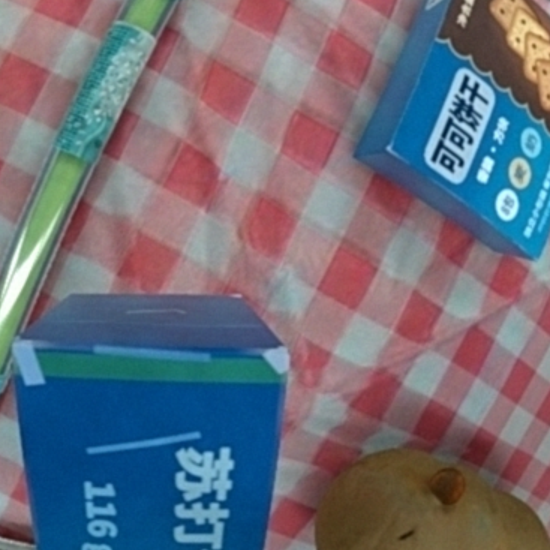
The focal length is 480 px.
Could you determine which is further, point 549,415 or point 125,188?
point 549,415

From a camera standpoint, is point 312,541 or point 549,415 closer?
point 312,541

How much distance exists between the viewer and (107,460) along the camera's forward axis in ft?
0.281

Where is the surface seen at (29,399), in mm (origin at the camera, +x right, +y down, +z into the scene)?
(-46, 24, 80)

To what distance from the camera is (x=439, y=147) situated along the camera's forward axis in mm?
255

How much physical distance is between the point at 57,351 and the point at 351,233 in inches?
9.58

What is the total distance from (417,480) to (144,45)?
29.0 cm

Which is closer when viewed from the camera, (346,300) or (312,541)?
(346,300)

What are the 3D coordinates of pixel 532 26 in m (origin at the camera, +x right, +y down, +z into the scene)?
(0.179, -0.160, 0.262)

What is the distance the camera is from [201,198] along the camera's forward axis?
279 mm

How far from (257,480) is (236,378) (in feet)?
0.078

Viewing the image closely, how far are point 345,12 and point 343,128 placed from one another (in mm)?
79

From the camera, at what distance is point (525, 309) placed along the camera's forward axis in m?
0.349

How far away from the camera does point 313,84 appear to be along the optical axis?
0.285 meters

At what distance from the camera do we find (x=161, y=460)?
8.8 centimetres

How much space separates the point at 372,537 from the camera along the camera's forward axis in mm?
247

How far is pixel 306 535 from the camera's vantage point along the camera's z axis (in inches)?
13.21

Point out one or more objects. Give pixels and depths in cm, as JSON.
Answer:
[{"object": "blue cookie box", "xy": [125, 385], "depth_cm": 8.4}, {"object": "toy water gun", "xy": [41, 242], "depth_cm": 23.2}]
